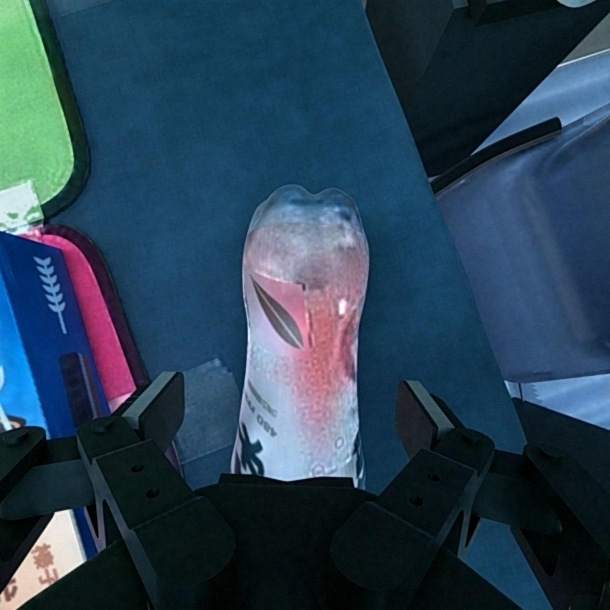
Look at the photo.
range to the spot at <492, 99> - 369 mm
extra depth of the pink cloth near <119, 361> over the spot at <291, 315> - 59 mm
the spot at <136, 457> distance from lens - 78 mm
the spot at <59, 299> distance to camera - 204 mm
the spot at <347, 359> camera depth - 171 mm
nearest pick (the spot at <60, 76>, the spot at <53, 503>) - The spot at <53, 503>
